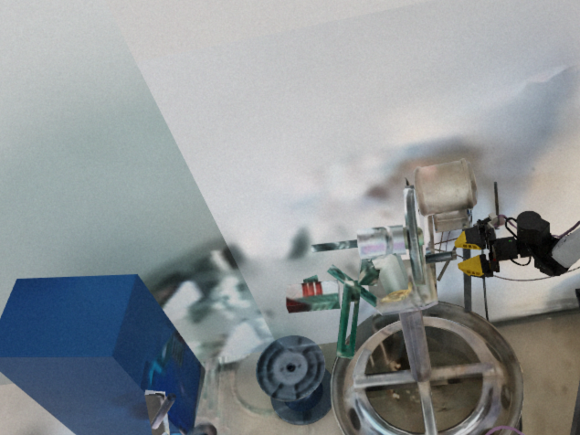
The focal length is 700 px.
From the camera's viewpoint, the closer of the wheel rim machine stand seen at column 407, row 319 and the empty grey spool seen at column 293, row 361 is the wheel rim machine stand.
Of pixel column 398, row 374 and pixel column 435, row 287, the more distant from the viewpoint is pixel column 398, row 374.
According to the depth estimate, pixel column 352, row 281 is 1.83 meters from the camera.
